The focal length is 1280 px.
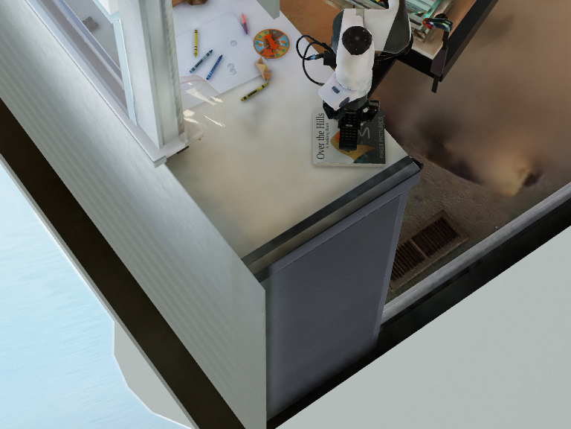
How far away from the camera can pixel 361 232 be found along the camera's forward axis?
10.765 feet

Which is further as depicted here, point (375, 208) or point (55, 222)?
point (55, 222)

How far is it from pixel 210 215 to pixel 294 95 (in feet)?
1.35

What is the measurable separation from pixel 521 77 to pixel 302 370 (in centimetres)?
151.2

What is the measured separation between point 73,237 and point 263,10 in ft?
4.15

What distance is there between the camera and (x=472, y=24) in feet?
14.66

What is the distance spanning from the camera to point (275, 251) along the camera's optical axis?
3090 millimetres

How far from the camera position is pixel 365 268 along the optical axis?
11.494 feet

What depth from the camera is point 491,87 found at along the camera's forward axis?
4.65m

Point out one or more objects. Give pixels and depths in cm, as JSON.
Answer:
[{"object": "round game spinner", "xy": [269, 43], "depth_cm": 338.6}, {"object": "transparent plastic sheet", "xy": [212, 103], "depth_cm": 324.8}]

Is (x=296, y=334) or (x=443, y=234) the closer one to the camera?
(x=296, y=334)

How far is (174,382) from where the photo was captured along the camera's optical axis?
407.4 centimetres

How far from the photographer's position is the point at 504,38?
15.604 ft

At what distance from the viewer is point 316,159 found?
3199 millimetres

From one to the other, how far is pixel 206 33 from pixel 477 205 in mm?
1409

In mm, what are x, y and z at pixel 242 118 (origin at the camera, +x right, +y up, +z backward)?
(-110, 247, -3274)

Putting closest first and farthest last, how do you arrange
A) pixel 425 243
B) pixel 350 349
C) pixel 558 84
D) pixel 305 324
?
pixel 305 324 → pixel 350 349 → pixel 425 243 → pixel 558 84

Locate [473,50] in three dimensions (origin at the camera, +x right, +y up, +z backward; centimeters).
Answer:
(69.8, 60.7, -472.7)
